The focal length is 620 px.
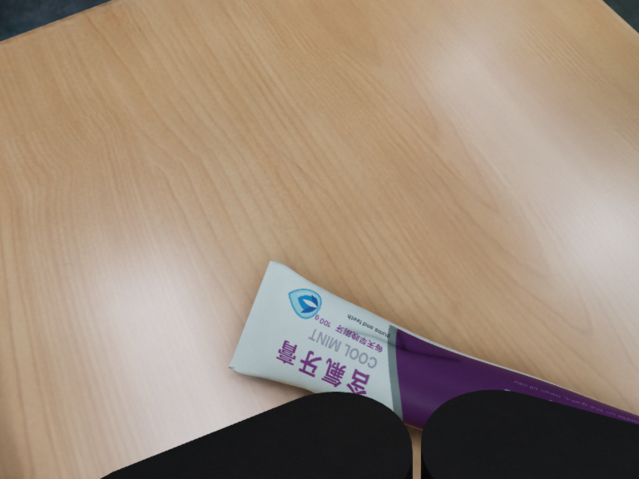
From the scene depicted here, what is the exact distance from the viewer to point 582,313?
25.2 cm

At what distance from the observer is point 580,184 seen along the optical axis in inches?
11.10

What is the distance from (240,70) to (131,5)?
0.276 ft

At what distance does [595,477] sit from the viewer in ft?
0.28

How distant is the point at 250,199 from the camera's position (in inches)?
11.45

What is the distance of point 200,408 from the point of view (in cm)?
24.6

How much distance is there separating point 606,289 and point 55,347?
0.23 meters

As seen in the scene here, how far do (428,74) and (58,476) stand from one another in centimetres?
24.6

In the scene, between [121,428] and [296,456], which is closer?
[296,456]

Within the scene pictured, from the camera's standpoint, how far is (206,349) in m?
0.26

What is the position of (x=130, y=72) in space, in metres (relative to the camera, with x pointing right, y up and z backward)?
(-0.100, 0.088, -0.335)

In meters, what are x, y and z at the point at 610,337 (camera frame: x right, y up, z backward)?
(0.117, -0.039, -0.247)

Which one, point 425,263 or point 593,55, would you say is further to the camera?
point 593,55

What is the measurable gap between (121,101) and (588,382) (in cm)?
25.8

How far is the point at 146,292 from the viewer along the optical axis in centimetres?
27.2

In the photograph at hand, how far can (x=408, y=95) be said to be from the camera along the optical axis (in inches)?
12.37

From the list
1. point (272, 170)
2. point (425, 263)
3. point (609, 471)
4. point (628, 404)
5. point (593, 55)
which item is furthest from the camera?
point (593, 55)

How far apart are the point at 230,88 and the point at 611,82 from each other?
19.4 centimetres

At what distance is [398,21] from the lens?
0.34 m

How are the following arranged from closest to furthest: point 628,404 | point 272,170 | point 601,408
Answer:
1. point 601,408
2. point 628,404
3. point 272,170

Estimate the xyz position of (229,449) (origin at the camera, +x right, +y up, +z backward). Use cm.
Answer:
(-1.4, -3.2, -9.7)
